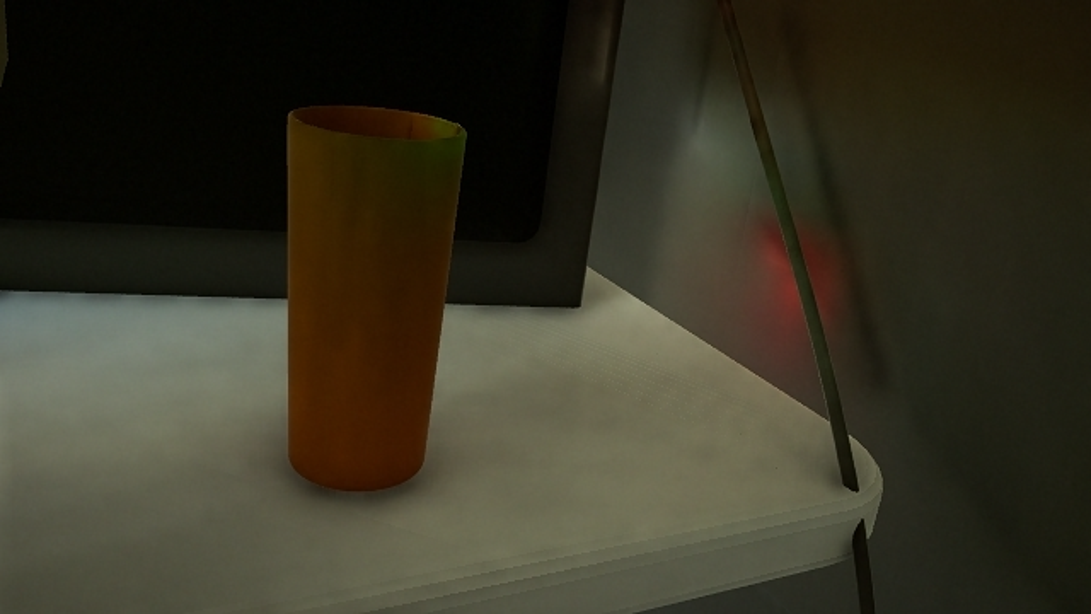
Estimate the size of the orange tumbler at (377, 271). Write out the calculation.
True size ≈ 13.0 cm
Edges: (377, 107), (377, 490)
Apparent size = 490 - 107 = 383 px
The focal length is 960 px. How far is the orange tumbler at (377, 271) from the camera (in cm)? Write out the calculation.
Depth = focal length * true size / apparent size = 960 * 13.0 / 383 = 32.6 cm
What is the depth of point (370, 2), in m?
0.439
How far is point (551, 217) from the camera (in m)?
0.509
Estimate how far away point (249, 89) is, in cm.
43.9
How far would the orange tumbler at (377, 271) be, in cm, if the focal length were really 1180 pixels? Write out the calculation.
Depth = focal length * true size / apparent size = 1180 * 13.0 / 383 = 40.1 cm
